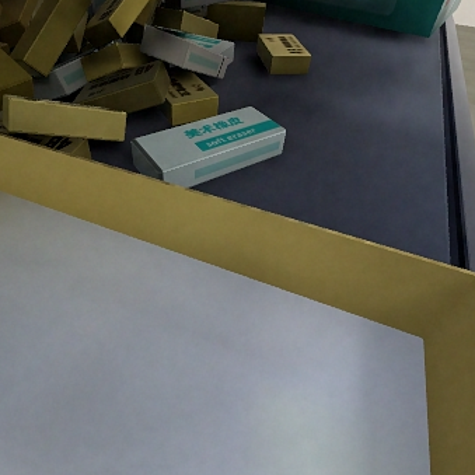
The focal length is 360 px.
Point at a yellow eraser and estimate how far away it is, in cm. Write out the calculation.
Position in the image: (107, 118)
Opposite edges: (61, 135), (65, 102)
Size in pixels = √((65 − 61)² + (135 − 102)²) = 33 px
True size ≈ 1.1 cm
Distance = focal length × true size ÷ size in pixels = 360 × 1.1 ÷ 33 = 12.0 cm
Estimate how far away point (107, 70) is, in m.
0.152
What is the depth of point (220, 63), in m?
0.180
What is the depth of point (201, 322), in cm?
8.3
